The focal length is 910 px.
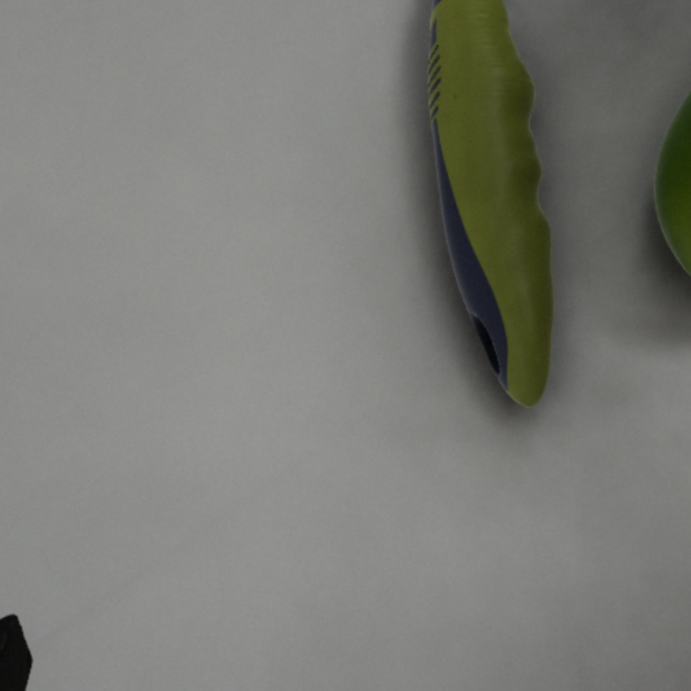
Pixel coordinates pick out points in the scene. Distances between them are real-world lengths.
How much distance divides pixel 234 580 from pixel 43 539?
0.178 feet

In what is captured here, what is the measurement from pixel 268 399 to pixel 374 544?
5.1cm

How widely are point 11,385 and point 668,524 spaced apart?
7.46 inches

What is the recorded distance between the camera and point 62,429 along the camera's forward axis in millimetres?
260

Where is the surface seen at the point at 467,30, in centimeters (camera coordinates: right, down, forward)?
(3.3, -8.5, 24.7)

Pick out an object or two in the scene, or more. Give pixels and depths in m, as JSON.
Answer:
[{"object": "brush", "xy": [493, 274], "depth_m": 0.238}]

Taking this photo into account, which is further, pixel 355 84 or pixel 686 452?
pixel 355 84

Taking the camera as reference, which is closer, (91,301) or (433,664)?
(433,664)

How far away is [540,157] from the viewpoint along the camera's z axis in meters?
0.275

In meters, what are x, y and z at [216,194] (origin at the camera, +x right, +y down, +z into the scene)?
(-0.039, -0.045, 0.273)

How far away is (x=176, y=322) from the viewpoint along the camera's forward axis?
0.265 meters

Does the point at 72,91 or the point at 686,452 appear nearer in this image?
the point at 686,452

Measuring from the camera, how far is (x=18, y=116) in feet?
0.914

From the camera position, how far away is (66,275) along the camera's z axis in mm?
268

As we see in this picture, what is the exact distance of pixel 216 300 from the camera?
26.7 centimetres

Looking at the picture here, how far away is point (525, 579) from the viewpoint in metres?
0.250

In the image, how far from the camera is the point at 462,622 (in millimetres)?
248

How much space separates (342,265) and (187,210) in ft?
0.162
